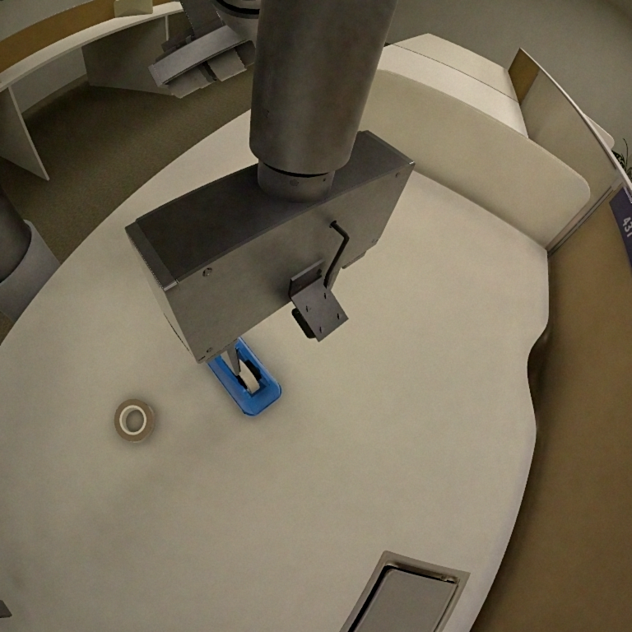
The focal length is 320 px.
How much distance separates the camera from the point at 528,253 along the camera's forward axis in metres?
0.587

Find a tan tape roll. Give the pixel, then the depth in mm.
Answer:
[131,406], 324 mm

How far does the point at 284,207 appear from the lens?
0.138m

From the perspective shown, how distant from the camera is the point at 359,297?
0.458 m

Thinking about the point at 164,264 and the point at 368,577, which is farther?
the point at 368,577

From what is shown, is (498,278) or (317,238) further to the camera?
(498,278)

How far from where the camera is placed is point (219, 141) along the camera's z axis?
0.597 meters

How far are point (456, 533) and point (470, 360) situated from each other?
0.823ft

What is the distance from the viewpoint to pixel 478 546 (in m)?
0.308

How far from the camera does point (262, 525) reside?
29.9 cm

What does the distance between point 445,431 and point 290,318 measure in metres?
0.259

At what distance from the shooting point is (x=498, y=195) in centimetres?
58.3

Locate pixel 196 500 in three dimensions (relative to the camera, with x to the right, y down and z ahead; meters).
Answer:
(-0.135, 0.209, 0.300)

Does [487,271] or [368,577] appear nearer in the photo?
[368,577]

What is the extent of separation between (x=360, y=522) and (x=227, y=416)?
203 millimetres

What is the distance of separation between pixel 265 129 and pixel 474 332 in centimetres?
45.8

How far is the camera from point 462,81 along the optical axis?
3.907ft

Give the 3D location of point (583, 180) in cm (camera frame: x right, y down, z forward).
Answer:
(54.0, -27.3, 43.8)
